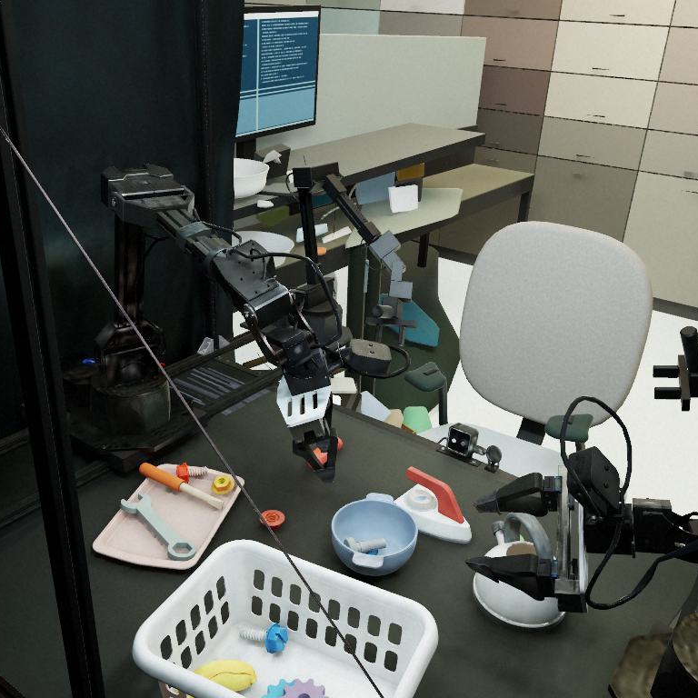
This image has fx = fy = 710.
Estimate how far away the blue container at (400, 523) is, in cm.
103.5
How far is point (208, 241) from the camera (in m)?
0.863
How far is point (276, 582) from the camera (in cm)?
94.7
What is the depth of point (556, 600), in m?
0.886
